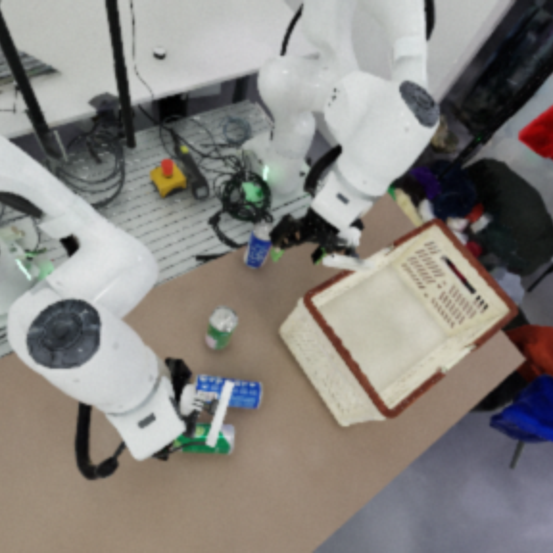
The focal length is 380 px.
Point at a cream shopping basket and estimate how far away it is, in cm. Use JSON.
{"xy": [352, 367], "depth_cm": 64.2}
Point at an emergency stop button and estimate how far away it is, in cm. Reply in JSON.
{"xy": [175, 181], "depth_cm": 107.9}
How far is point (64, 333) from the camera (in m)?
0.349
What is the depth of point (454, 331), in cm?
91.8
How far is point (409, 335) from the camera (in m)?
0.924
